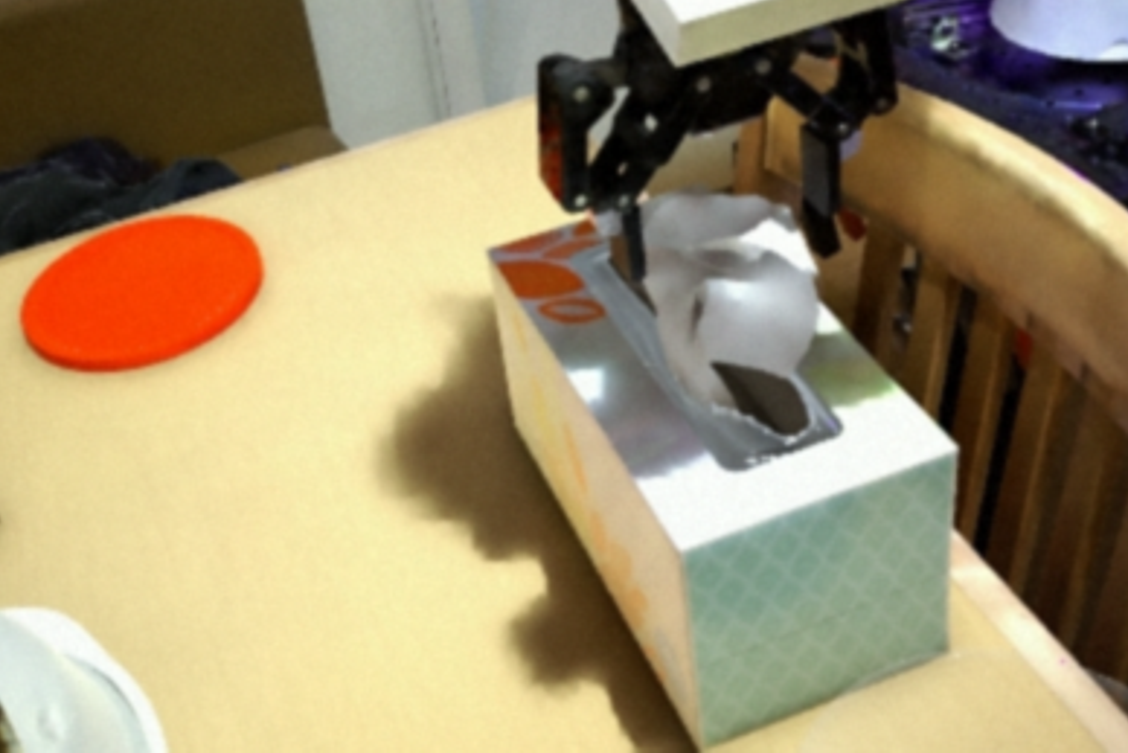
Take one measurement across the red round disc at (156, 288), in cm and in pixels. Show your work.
Actual span ≈ 15.7 cm
Endpoints: (23, 333), (261, 254)
Apparent span = √((261 − 23)² + (333 − 254)²) = 251 px
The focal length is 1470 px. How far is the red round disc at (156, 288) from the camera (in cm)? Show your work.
Distance = focal length × actual span ÷ apparent span = 1470 × 15.7 ÷ 251 = 91.9 cm
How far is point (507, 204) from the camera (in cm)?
98.9
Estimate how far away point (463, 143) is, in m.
1.066
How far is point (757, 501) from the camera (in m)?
0.566
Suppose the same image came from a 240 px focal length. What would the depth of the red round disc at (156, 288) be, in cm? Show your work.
Distance = focal length × actual span ÷ apparent span = 240 × 15.7 ÷ 251 = 15.0 cm
